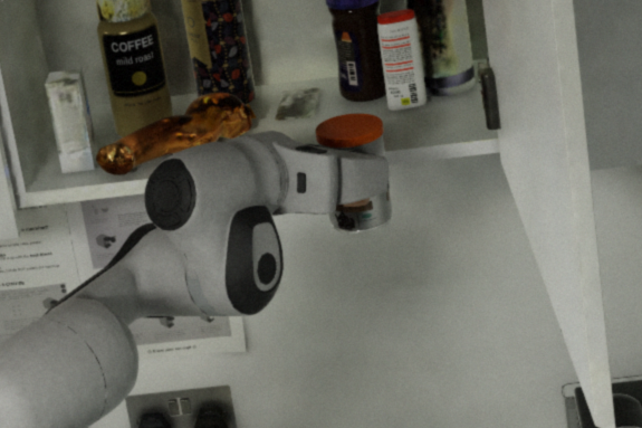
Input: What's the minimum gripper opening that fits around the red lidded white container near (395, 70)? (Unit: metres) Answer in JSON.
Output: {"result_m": 0.05}
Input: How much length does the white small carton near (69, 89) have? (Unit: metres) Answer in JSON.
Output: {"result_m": 0.16}
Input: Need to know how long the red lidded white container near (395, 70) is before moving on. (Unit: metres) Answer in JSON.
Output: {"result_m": 0.12}
